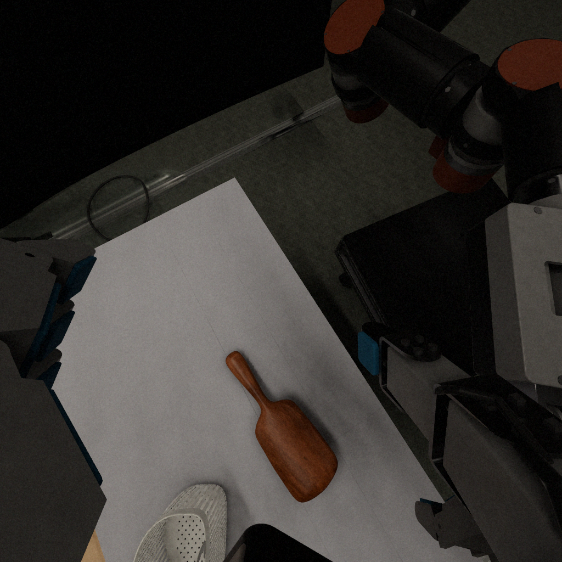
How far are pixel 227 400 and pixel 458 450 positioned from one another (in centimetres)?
40.3

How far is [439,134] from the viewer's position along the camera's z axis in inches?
11.45

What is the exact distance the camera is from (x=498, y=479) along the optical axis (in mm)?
65

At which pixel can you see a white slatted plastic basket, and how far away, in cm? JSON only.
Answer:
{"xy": [186, 502], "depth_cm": 37.9}

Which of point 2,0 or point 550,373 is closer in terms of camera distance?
point 550,373

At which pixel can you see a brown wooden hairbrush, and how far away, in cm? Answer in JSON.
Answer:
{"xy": [292, 433], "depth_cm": 36.8}

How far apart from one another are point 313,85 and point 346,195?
0.744 metres

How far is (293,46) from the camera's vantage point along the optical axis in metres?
1.248

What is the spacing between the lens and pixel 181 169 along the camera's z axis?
4.091 ft

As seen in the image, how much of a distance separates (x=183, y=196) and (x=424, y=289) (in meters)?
1.145

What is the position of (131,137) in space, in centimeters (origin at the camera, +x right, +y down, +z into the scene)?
(-75.7, -72.6, 120.1)

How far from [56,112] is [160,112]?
41.2cm

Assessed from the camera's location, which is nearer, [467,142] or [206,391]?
[467,142]

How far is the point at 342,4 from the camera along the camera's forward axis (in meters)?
0.343

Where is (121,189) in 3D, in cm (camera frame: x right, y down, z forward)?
(-81.9, -46.9, 121.8)

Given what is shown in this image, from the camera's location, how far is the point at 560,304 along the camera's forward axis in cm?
15.0

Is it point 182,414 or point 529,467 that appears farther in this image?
point 182,414

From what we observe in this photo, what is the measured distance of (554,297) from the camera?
15.4cm

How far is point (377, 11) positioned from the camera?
31.8cm
